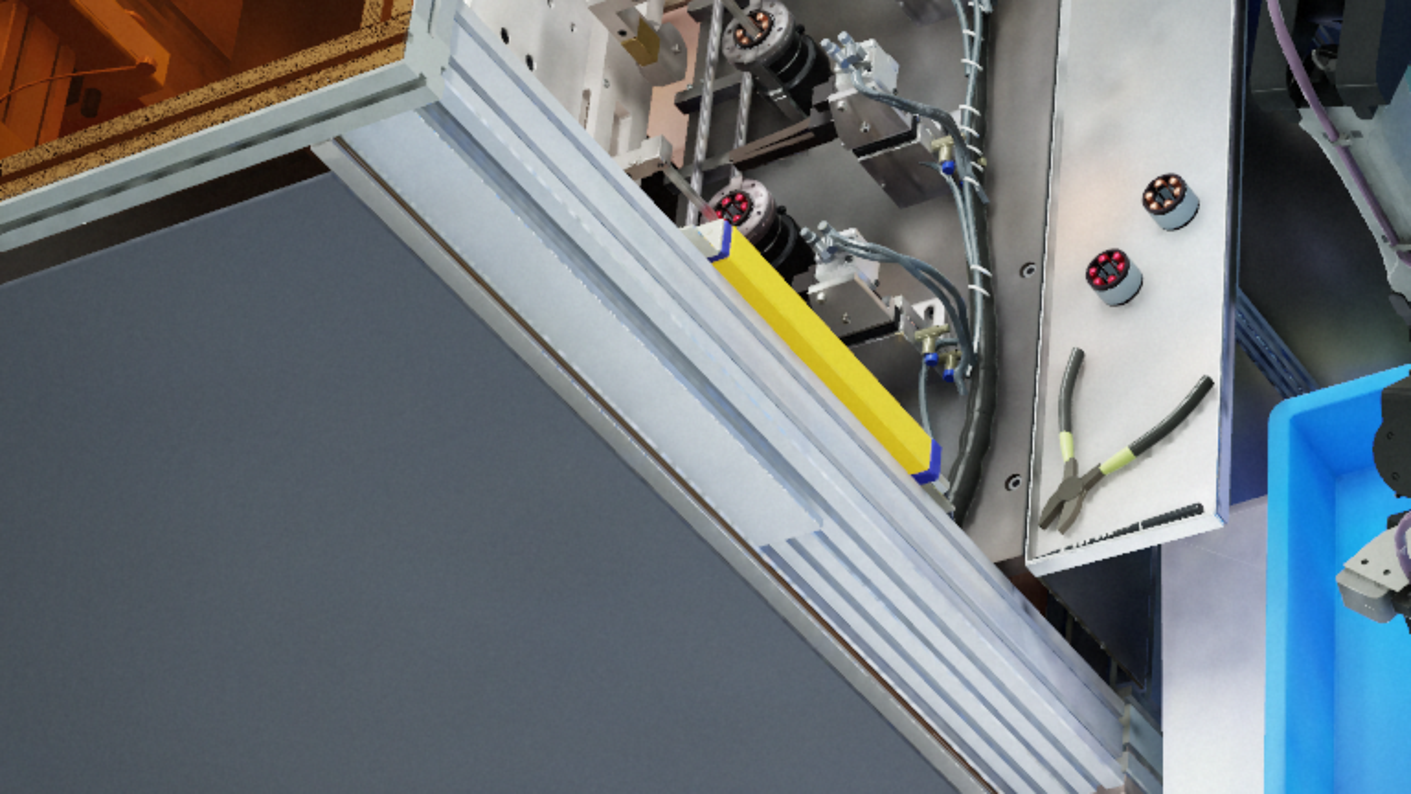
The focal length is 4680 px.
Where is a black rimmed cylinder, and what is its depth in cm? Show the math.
Location: (1110, 267)
Endpoints: (1094, 257), (1134, 297)
Apparent span = √((1134 − 1094)² + (297 − 257)²) = 57 px
Physical span ≈ 4.3 cm
Distance from the camera = focal length × physical span ÷ apparent span = 4680 × 4.3 ÷ 57 = 353.1 cm
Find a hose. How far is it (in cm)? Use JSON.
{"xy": [947, 120], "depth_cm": 347.4}
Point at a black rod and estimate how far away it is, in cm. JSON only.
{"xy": [1178, 513], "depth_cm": 324.1}
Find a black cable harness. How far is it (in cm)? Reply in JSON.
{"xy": [970, 473], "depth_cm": 334.6}
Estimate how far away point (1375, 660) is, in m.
3.26
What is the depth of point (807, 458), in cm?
308.7
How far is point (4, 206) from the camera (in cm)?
291.5
